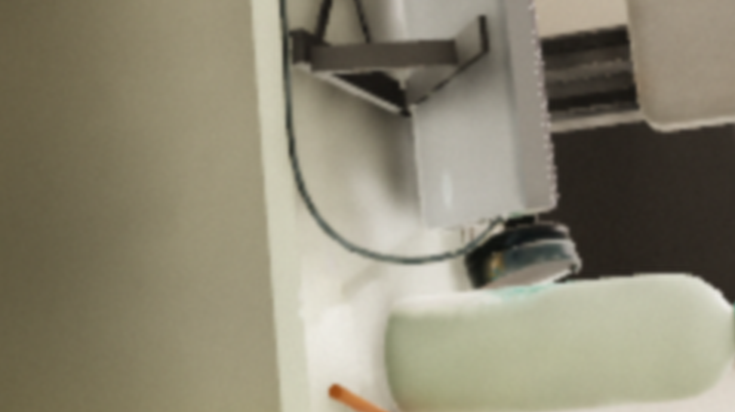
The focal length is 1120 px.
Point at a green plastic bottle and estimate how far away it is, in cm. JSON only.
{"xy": [585, 342], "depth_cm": 60.1}
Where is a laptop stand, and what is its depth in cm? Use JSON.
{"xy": [312, 47], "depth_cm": 57.7}
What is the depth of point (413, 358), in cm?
62.6
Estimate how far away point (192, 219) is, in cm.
58.9
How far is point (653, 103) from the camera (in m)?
1.131
